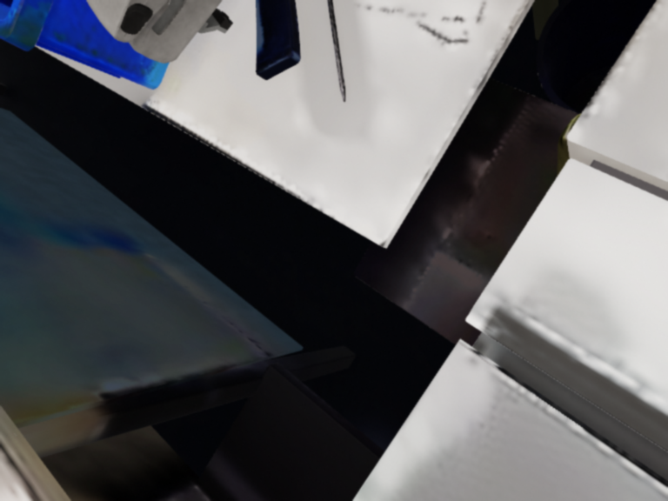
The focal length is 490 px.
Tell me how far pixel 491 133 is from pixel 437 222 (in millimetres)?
136

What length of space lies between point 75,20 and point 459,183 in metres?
0.493

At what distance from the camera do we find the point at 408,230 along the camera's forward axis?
0.679m

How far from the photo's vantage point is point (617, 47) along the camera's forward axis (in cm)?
92.2

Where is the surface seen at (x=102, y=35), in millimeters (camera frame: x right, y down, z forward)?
(-264, -245, 553)

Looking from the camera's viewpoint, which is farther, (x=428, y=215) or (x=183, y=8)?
(x=428, y=215)

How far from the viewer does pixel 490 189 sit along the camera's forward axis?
0.638 m

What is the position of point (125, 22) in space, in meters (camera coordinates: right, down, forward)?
(-0.178, -0.195, 0.415)

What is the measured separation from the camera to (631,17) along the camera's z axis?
0.836 metres

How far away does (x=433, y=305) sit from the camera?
0.653 meters

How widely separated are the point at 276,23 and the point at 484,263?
15.25 inches

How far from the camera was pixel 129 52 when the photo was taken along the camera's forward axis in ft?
1.932

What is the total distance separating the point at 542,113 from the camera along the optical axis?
620 millimetres

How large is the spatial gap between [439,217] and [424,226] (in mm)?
24

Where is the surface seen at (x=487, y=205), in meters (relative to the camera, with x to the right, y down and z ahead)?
(0.201, -0.059, 0.637)

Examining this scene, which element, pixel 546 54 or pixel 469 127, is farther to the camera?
pixel 546 54

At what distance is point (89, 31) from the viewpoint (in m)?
0.540

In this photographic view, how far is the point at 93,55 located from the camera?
0.555m

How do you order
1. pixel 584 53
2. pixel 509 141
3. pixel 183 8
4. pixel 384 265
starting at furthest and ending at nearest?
pixel 584 53, pixel 384 265, pixel 509 141, pixel 183 8

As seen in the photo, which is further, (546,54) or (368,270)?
(546,54)

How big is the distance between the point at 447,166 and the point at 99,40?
454 millimetres

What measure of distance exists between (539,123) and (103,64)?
1.765 ft

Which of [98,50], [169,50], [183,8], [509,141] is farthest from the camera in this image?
[509,141]
